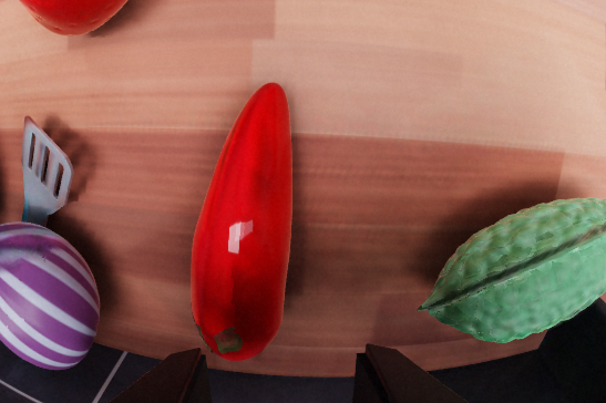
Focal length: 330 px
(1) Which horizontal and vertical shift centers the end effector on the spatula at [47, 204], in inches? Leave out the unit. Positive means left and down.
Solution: (3.7, -1.6)
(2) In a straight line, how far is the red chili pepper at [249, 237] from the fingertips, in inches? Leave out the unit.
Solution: 1.6
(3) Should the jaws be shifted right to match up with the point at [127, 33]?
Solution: No
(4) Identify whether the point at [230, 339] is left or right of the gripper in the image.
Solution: left
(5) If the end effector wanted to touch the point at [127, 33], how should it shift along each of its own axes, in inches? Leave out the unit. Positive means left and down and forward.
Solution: (2.0, -4.0, 1.0)
